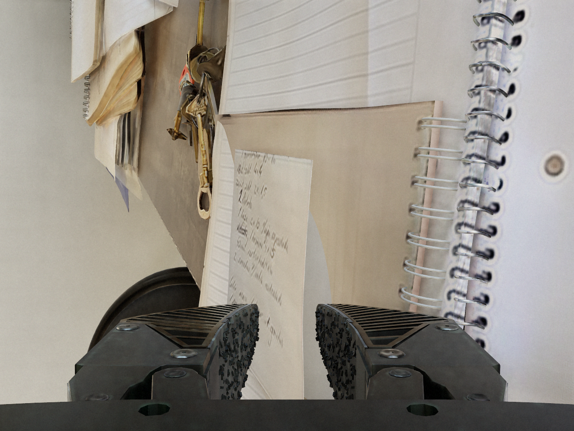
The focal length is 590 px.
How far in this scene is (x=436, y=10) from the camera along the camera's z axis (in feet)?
0.59

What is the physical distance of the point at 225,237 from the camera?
342 mm

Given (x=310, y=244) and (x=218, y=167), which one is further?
(x=218, y=167)

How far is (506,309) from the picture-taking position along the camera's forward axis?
0.517 feet

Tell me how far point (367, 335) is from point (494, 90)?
7.7 cm

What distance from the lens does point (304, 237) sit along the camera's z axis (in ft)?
0.65

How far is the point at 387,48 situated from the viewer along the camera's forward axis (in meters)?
0.20

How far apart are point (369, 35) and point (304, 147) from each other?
57mm

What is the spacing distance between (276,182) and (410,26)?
0.08 metres

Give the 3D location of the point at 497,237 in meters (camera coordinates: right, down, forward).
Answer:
(0.057, 0.006, 0.160)

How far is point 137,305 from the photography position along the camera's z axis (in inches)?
23.77

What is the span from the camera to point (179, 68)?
52.0 cm

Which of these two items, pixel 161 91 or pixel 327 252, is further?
pixel 161 91

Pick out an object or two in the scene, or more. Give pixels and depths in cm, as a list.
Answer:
- spiral notebook [90, 57]: 68.8 cm
- beige spiral notepad [363, 154]: 20.8 cm

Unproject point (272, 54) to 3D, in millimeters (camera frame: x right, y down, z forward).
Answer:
(-8, -83, 305)

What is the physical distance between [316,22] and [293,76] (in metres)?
0.03

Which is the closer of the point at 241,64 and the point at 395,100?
the point at 395,100

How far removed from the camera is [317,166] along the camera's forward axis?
242 millimetres
